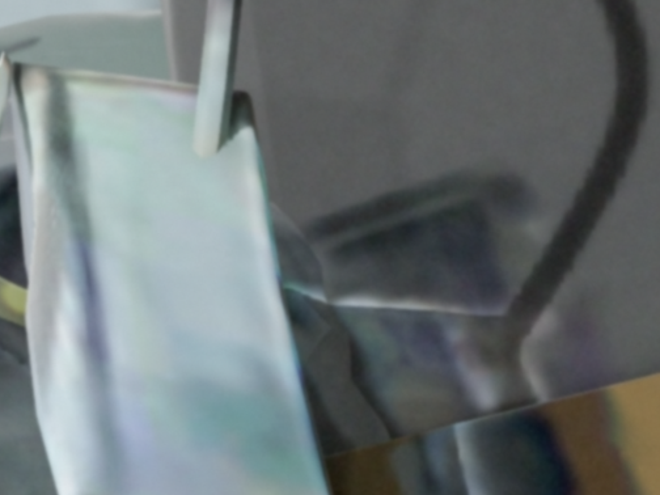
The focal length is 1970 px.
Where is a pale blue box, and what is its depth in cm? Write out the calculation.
Position in the image: (164, 307)
Edges: (36, 409), (297, 355)
Apparent span = √((297 − 36)² + (409 − 355)²) = 267 px
Real span ≈ 5.3 cm
Distance from the camera = focal length × real span / apparent span = 1970 × 5.3 / 267 = 39.1 cm
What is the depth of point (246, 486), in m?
0.37
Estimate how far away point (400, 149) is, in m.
0.56
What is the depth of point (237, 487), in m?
0.37
